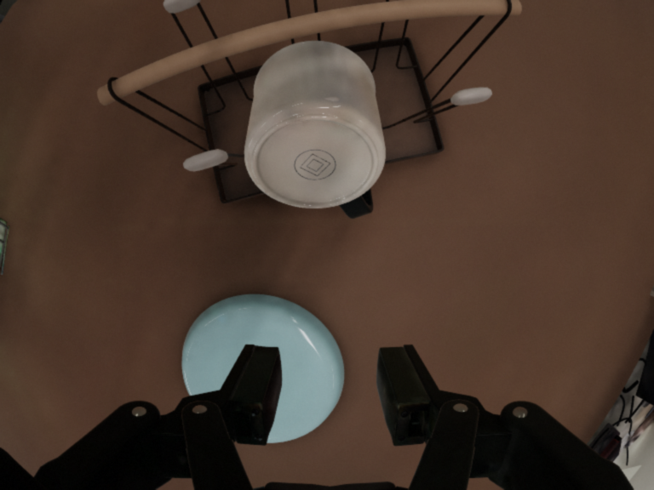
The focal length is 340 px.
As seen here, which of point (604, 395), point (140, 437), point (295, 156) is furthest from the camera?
point (604, 395)

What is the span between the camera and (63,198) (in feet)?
1.079

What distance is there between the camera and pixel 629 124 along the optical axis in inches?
12.82

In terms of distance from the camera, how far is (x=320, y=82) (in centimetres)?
17.2

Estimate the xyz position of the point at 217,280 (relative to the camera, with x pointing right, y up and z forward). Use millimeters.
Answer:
(-114, -37, 340)

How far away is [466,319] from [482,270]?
0.188 feet

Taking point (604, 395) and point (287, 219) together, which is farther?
point (604, 395)

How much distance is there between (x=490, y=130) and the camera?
327 millimetres

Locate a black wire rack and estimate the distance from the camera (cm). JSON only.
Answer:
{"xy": [228, 116], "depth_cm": 32.2}

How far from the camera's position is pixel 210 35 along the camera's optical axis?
12.34 inches

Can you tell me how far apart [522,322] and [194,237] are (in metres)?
0.383

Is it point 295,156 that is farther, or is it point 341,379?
point 341,379

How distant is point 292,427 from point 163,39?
0.464 meters

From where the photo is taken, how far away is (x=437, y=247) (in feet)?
1.114

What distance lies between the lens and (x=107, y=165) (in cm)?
32.6

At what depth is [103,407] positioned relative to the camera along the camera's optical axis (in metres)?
0.357

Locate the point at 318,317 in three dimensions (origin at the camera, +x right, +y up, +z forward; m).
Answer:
(-0.009, -0.075, 0.345)

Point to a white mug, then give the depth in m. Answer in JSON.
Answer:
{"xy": [308, 162], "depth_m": 0.193}

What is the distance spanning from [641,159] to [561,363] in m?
0.317
